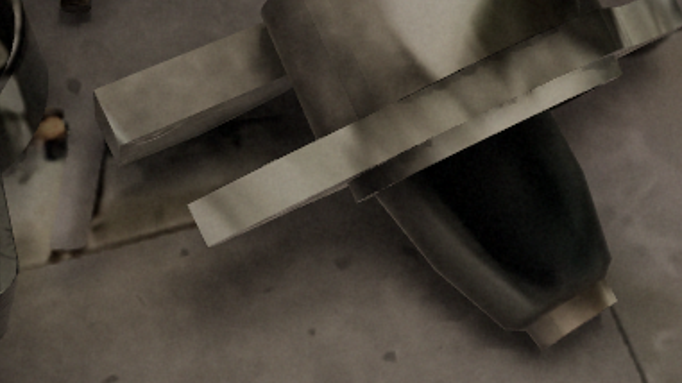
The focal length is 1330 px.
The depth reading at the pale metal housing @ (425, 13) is 27.5 cm.
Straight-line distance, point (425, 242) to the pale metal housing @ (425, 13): 6.0 cm.
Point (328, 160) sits 28.0 cm from the camera.
